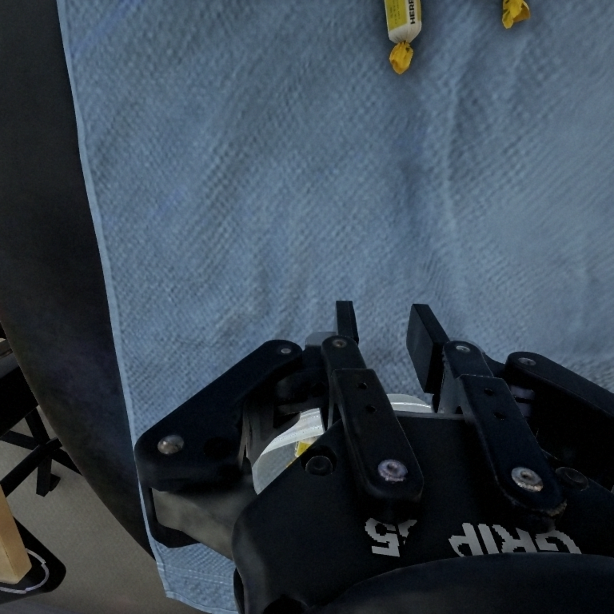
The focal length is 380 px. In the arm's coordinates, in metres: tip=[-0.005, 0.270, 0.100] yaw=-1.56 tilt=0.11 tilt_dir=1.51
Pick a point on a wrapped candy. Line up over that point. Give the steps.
Wrapped candy: pixel (403, 14)
Going straight down, the gripper lands at: (374, 268)
Error right in the image ~ 0.000 m
Error up in the image ~ 0.130 m
Image right, in the arm's axes = (cos(yaw), sin(yaw)) = (cos(-1.56), sin(-1.56)) = (0.011, -1.000)
Image up, in the arm's axes = (-sin(yaw), cos(yaw)) = (1.000, 0.011)
Move = error right * image right + error up * image up = 0.000 * (0.011, -1.000) + 0.130 * (1.000, 0.011) = (0.130, 0.001) m
Goal = tip + move = (-0.005, 0.270) + (0.130, 0.001) = (0.125, 0.271) m
Distance to move = sqrt(0.130**2 + 0.001**2) = 0.130 m
Lined up before the move (within 0.02 m)? 0.130 >= 0.02, so no
